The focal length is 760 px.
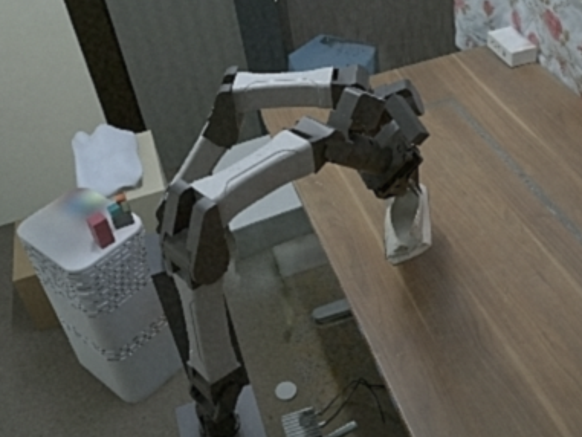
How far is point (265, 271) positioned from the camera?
2843mm

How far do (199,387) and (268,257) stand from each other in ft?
5.519

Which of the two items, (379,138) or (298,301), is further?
(298,301)

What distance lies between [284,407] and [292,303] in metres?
0.434

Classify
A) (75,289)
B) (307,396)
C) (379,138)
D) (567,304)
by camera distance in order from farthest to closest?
(307,396) → (75,289) → (567,304) → (379,138)

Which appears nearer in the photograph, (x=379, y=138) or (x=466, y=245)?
(x=379, y=138)

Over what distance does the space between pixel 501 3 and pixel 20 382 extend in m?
1.971

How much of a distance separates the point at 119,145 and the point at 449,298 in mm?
1562

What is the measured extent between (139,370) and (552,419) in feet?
4.863

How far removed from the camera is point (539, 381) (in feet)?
4.195

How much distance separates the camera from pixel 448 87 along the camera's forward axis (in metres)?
2.000

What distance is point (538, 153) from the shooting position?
5.686ft

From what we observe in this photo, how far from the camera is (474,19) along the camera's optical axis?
7.129ft

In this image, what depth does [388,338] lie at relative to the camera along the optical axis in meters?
1.392

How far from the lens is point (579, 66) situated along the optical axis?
1.780 meters

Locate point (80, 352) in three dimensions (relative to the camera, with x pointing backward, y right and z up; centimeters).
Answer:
(-253.3, -70.8, -44.8)

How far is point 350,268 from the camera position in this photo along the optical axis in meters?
1.543

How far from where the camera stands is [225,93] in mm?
1346

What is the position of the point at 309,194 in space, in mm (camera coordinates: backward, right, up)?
(-1744, 41, 55)

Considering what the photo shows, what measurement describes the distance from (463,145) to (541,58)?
1.380 ft

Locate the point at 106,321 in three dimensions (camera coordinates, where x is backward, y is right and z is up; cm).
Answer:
(-222.3, -54.5, -30.3)

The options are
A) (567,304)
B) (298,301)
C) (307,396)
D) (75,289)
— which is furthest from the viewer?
(298,301)

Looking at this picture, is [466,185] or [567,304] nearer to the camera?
[567,304]
